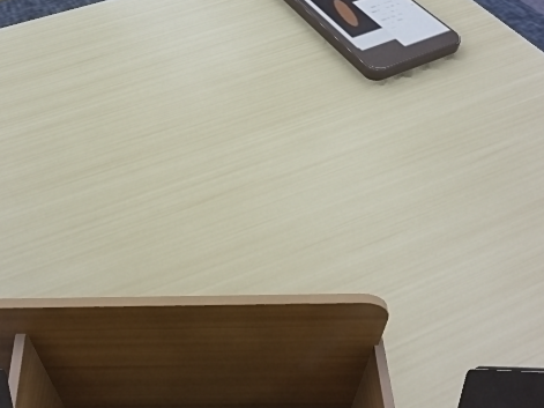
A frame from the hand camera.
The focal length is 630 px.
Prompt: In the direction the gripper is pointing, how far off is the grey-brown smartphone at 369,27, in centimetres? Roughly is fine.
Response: 34 cm

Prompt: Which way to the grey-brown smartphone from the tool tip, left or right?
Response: right

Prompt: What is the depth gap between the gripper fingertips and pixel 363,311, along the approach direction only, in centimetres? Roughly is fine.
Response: 5 cm

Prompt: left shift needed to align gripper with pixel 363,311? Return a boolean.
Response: false

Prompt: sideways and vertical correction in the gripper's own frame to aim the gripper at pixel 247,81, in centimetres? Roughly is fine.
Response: 2 cm to the right, 4 cm down

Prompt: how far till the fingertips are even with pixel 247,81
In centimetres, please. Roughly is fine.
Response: 31 cm

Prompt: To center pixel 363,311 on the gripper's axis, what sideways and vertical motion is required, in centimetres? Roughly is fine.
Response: 3 cm to the right, 2 cm down

